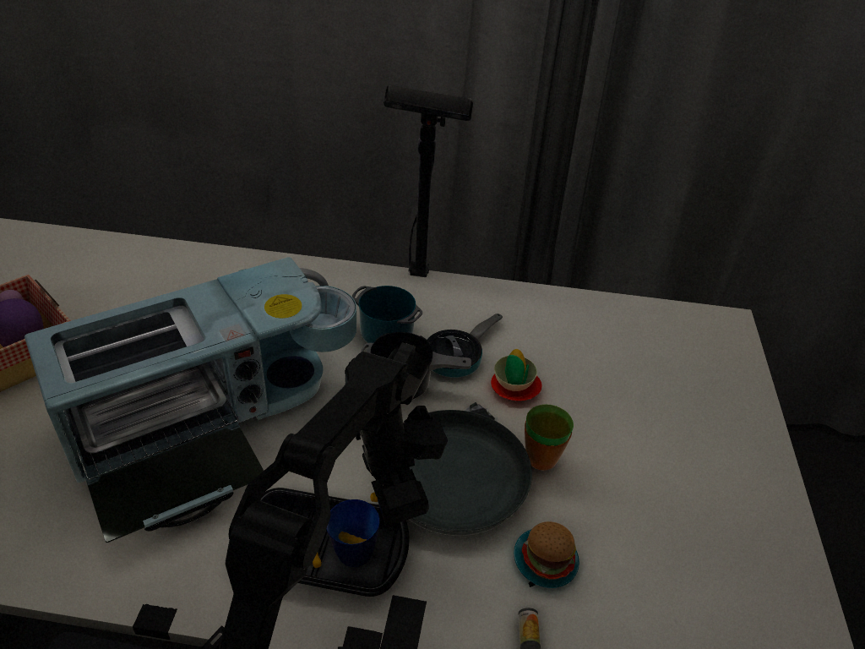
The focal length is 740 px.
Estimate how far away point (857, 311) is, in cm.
205.3
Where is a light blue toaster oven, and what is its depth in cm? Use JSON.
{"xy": [237, 334], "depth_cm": 118.1}
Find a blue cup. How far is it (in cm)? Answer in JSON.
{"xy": [358, 520], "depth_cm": 111.4}
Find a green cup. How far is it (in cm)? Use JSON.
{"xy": [545, 428], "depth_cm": 126.6}
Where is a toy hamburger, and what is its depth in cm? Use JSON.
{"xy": [541, 554], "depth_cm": 106.3}
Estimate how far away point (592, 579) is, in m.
1.102
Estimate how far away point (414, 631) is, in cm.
102.7
